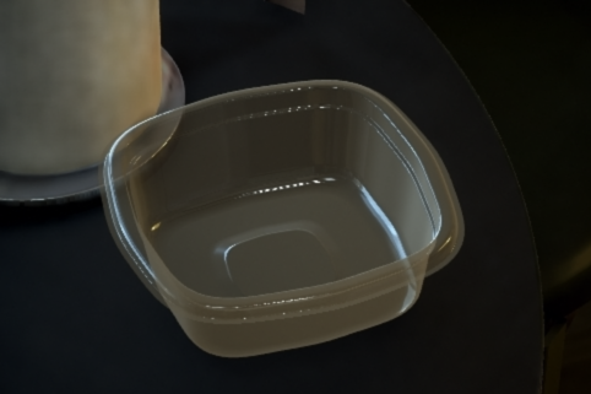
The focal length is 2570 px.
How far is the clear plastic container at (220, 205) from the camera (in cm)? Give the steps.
Real span ≈ 17.7 cm
Edges: (129, 265), (442, 161)
Span in pixels = √((442 - 129)² + (265 - 161)²) = 330 px
Distance from the camera = focal length · real span / span in pixels = 2570 · 17.7 / 330 = 137.8 cm
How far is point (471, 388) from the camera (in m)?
1.31
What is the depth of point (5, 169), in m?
1.41
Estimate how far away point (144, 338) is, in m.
1.34
